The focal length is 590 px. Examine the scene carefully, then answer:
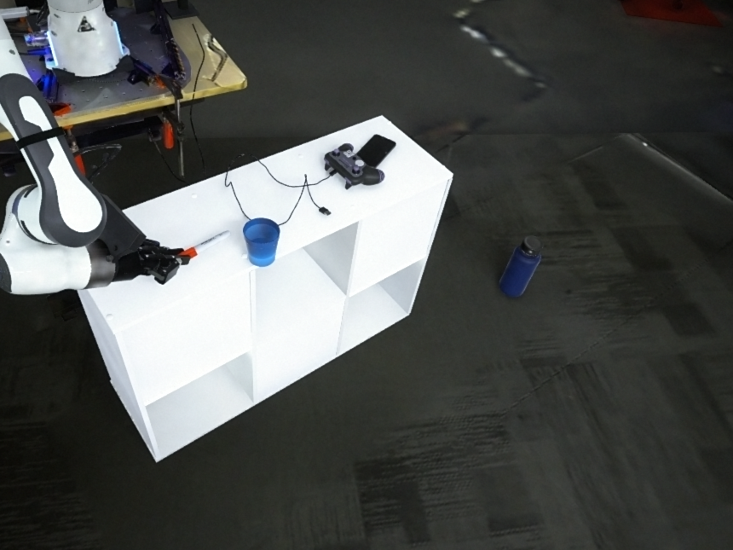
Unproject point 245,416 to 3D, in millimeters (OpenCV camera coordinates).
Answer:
(-346, 405, 1670)

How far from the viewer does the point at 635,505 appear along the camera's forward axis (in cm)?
165.8

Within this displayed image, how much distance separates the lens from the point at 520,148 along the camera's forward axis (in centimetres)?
271.1

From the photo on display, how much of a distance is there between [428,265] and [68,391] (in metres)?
1.24

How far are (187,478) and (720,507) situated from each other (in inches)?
58.56

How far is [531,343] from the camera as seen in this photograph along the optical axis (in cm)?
198.3

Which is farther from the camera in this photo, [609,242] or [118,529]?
[609,242]

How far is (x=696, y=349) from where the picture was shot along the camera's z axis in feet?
6.77

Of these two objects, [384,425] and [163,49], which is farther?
[384,425]

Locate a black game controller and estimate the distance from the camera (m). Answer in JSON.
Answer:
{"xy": [334, 159], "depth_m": 1.445}

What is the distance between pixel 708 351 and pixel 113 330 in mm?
1926

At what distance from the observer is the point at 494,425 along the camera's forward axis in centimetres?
176.0

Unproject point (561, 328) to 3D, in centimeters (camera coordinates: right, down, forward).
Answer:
(66.9, 18.5, 204.2)

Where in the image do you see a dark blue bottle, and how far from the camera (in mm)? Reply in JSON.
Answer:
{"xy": [524, 257], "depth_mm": 1971}

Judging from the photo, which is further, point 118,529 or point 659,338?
point 659,338

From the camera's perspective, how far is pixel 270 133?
254.8cm

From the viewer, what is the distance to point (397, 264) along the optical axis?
66.31 inches

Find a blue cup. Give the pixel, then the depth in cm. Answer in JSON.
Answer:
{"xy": [262, 239], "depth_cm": 126.0}

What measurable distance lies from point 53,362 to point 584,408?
5.281 feet

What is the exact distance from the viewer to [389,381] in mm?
1811
